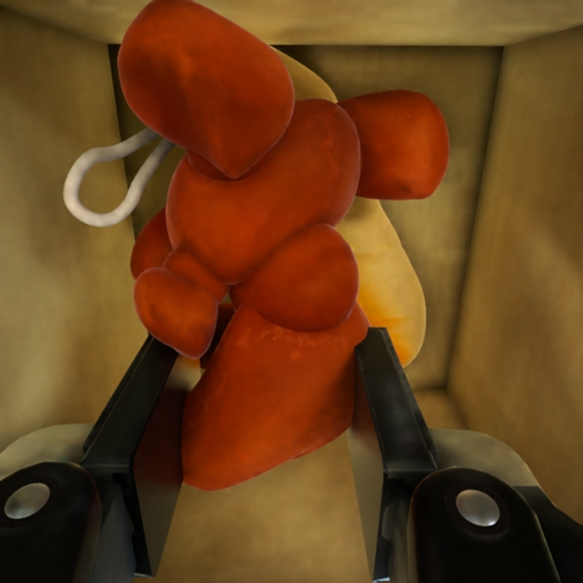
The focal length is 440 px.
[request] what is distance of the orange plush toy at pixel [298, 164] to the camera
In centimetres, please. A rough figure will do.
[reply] 6 cm
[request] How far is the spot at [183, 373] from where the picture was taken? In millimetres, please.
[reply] 76 mm
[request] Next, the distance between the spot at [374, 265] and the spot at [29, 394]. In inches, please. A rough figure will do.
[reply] 3 in
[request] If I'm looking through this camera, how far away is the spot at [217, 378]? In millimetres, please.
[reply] 73 mm
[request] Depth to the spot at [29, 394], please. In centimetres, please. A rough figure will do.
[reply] 8 cm
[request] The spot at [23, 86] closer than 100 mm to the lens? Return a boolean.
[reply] true
